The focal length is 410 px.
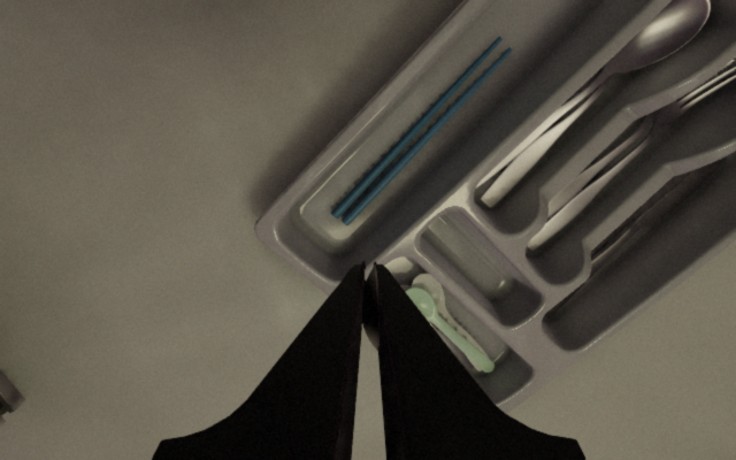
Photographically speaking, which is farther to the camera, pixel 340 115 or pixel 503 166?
pixel 503 166

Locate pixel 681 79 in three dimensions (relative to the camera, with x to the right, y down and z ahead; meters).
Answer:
(0.219, -0.105, 0.285)

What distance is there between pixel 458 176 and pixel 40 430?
0.417 meters

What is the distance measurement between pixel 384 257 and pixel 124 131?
206mm

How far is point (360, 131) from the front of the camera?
0.265m

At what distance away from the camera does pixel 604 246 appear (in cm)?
37.4

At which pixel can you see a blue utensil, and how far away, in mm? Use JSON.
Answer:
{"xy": [365, 199], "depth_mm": 319}

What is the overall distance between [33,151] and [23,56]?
0.061 metres

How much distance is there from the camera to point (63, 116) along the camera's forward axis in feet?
0.918

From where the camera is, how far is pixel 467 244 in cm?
34.9

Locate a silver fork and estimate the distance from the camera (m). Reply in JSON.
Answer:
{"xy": [666, 113], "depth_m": 0.333}

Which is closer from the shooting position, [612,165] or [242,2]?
[242,2]

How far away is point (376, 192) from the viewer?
1.044 feet

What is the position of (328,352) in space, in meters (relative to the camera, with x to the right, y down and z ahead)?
(-0.009, 0.028, 0.094)

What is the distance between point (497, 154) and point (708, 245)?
20.6 cm

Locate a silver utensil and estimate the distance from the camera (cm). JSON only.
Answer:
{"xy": [492, 193], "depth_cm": 33.8}

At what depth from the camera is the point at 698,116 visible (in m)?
0.335

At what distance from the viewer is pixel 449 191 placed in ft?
0.944

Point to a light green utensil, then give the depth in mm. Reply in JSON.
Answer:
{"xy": [426, 303], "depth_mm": 351}

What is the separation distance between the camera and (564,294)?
0.329 metres

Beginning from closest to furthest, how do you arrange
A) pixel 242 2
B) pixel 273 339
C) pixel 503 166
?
pixel 242 2
pixel 503 166
pixel 273 339
